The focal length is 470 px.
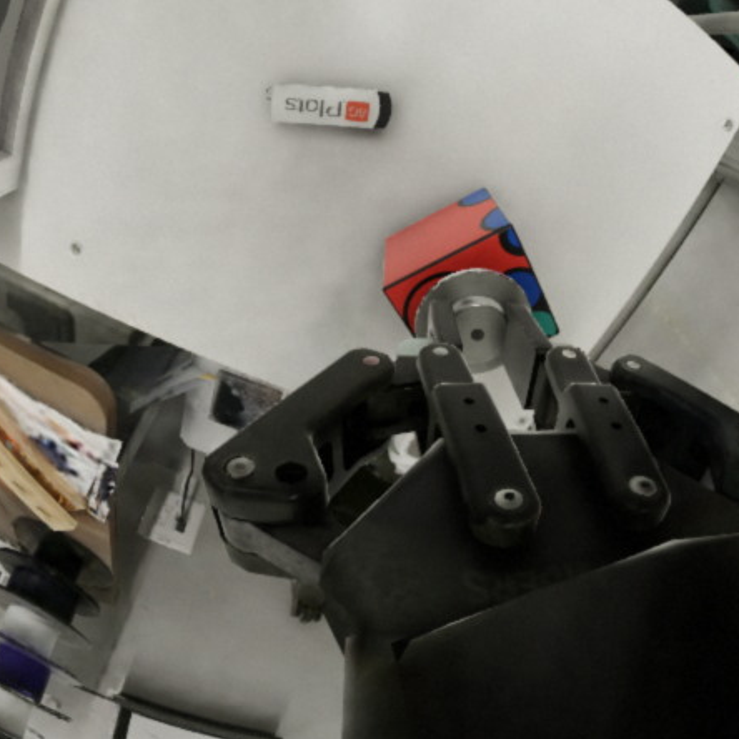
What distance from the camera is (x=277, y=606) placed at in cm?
95.3

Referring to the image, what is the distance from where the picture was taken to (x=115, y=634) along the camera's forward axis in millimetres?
739

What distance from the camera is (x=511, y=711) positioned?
31 mm

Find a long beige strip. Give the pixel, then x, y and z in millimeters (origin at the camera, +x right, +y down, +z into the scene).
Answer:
[17, 468], at (-417, 128, 436)

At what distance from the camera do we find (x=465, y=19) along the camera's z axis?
15.8 centimetres

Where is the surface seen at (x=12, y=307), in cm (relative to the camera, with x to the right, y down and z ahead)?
(-77.3, -10.9, 79.4)

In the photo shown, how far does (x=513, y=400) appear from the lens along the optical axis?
0.284 m

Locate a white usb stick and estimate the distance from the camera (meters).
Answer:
(305,110), 0.179 meters

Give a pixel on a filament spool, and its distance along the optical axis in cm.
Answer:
[12, 666], 43.0 cm

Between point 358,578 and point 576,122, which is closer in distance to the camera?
point 358,578

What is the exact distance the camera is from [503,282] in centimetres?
15.6

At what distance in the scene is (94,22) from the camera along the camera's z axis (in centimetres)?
15.6

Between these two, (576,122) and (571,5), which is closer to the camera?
(571,5)

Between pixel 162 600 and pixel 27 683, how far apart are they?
1.374 ft

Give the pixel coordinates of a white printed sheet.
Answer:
(67,435)

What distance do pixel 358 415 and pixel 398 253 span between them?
0.100 meters

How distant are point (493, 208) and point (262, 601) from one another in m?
1.015

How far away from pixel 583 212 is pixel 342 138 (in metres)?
0.126

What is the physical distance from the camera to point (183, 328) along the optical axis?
26.2 centimetres

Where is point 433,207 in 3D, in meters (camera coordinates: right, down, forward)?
(0.031, -0.078, 0.213)

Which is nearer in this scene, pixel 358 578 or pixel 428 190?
pixel 358 578
